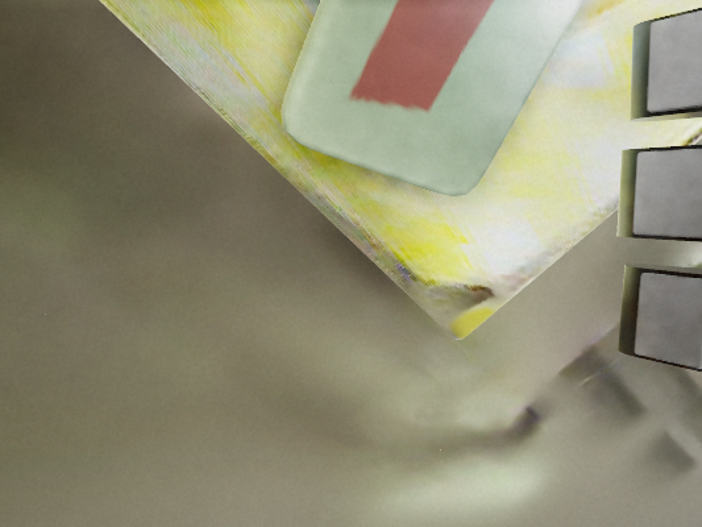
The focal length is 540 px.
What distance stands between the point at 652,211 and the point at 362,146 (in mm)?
93

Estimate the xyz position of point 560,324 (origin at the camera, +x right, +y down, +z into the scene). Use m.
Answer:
(0.583, 0.171, 1.482)

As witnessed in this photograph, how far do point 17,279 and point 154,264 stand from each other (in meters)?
0.220

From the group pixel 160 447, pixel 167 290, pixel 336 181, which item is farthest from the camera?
pixel 160 447

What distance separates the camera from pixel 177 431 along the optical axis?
1259 millimetres

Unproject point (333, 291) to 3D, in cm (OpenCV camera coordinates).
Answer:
(-3.6, 6.1, 117.8)

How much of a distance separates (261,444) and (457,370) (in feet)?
1.786

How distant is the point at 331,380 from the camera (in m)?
1.323

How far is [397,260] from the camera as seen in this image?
0.224m

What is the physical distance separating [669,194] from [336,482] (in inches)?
60.88

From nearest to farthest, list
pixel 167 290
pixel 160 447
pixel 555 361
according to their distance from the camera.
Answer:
1. pixel 167 290
2. pixel 160 447
3. pixel 555 361

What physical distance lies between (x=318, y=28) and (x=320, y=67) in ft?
0.035

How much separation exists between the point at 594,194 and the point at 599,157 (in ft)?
0.059

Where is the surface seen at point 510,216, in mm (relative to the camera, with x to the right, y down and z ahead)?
(68, -20, 228)

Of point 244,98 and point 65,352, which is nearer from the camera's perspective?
point 244,98

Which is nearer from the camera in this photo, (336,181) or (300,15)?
(300,15)

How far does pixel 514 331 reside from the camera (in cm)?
143.6

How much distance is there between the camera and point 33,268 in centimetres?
95.2

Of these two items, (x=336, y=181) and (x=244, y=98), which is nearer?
(x=244, y=98)

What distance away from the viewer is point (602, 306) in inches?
58.90

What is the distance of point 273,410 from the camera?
1.318 metres

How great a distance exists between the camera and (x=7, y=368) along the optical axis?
41.00 inches

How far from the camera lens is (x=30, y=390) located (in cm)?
108.3
